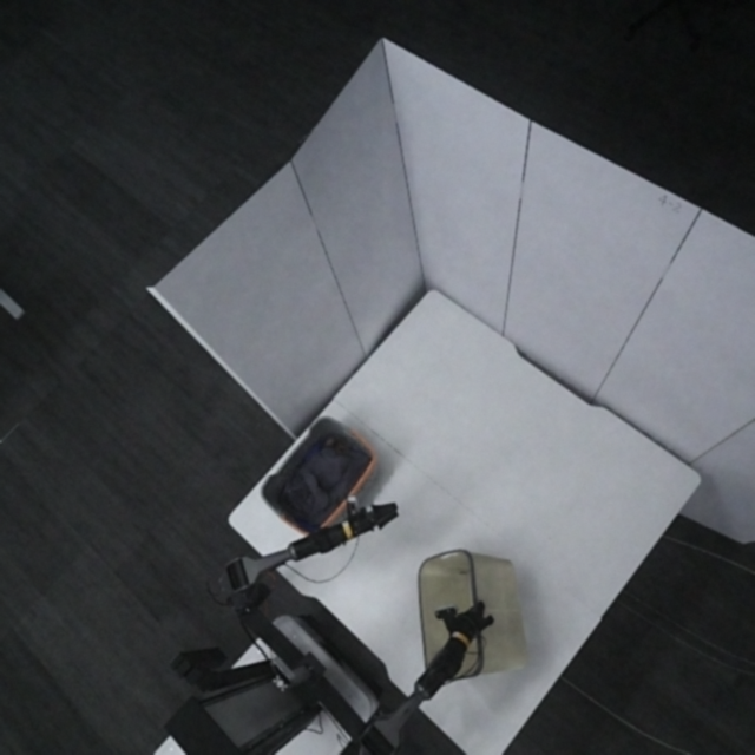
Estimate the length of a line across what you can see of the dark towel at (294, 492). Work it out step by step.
Actual size ≈ 12.7 cm
Opposite edges: (278, 498), (310, 488)
Apparent size = √((310 - 278)² + (498 - 488)²) = 34 px
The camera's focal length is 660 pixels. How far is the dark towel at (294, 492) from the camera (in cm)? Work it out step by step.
Distance from the camera = focal length · actual size / apparent size = 660 · 12.7 / 34 = 246.5 cm
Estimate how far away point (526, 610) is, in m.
2.168
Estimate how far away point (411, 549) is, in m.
2.284
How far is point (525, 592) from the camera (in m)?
2.187
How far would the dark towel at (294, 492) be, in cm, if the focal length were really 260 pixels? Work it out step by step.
Distance from the camera = focal length · actual size / apparent size = 260 · 12.7 / 34 = 97.1 cm
